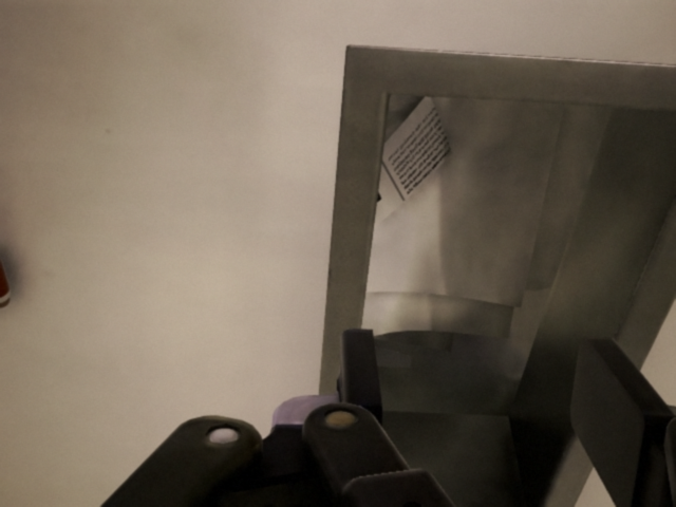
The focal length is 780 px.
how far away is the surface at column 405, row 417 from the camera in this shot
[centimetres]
56.6 cm, roughly.
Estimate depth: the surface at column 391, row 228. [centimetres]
That's 53.8 cm.
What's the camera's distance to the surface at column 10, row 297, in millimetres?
The depth is 368 mm.
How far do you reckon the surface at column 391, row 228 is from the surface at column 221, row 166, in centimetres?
Best guess: 23.5 cm.
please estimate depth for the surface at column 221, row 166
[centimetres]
31.9 cm or so.
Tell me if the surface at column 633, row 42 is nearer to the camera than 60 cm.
yes
